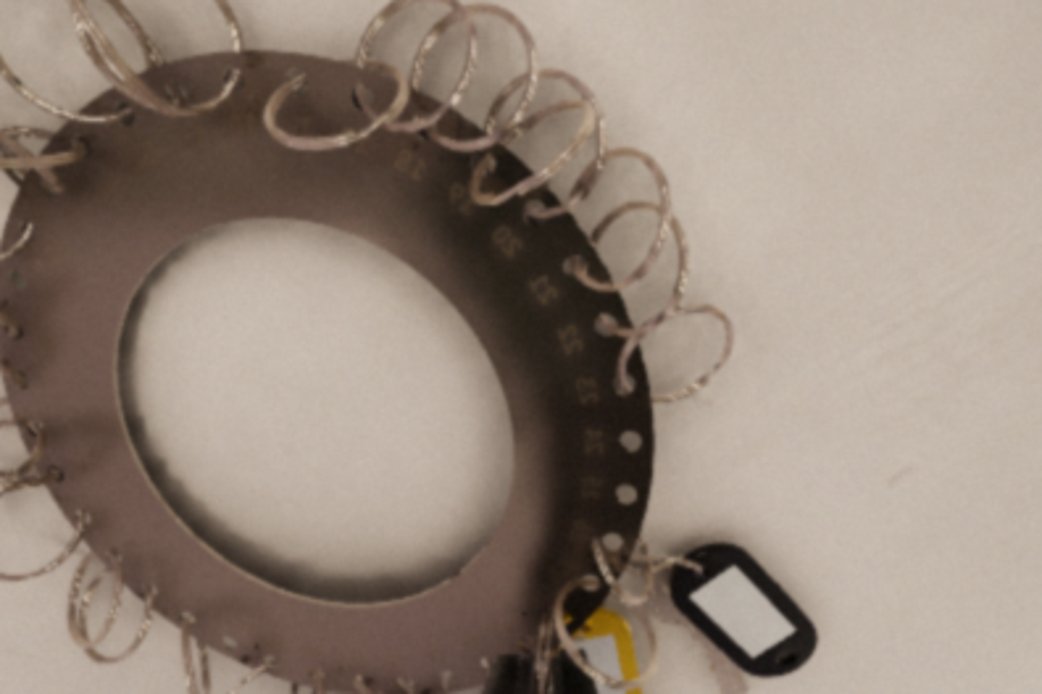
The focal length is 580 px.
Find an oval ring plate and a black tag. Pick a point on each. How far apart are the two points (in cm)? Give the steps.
Oval ring plate: pixel (551, 500), depth ~ 11.5 cm
Black tag: pixel (756, 626), depth ~ 14.3 cm
Difference across the image ~ 6.2 cm
Depth difference = 14.3 - 11.5 = 2.8 cm
Straight-line distance = sqrt(difference across the image**2 + depth difference**2) = sqrt(6.2**2 + 2.8**2) = 6.8 cm
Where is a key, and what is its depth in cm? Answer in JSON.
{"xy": [735, 676], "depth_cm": 15.3}
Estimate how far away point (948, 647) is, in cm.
15.0
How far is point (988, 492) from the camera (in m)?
0.132
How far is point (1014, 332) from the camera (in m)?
0.118
